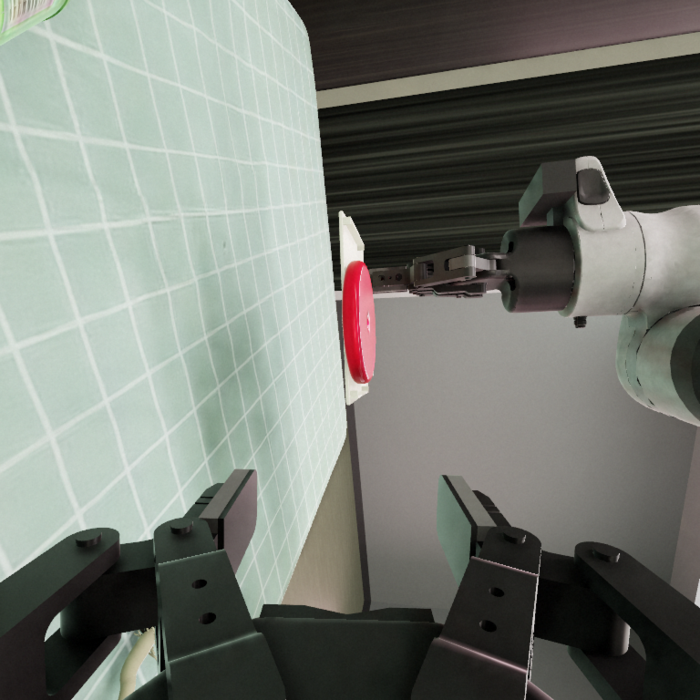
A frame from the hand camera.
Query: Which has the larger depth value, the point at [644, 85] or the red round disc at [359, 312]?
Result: The point at [644, 85] is further away.
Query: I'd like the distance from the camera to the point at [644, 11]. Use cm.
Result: Around 82.2 cm.
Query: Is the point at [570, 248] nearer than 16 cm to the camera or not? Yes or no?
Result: no
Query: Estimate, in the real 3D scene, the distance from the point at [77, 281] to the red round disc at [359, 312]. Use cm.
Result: I get 16.9 cm.
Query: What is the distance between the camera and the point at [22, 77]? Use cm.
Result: Close to 20.1 cm.
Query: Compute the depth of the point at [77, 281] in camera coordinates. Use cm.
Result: Looks like 22.9 cm.
